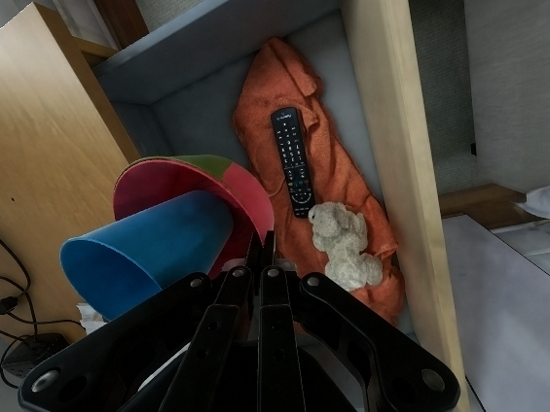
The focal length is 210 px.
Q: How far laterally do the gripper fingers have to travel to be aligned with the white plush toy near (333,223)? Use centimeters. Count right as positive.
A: 10.2
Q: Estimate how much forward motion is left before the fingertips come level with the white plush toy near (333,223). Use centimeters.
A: 19.3
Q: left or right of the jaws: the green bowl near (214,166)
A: left
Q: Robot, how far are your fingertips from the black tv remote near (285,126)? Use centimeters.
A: 27.9
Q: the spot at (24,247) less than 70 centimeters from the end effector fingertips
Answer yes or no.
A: Yes
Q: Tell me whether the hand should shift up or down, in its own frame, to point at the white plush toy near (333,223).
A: down
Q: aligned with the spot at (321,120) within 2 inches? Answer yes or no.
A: No
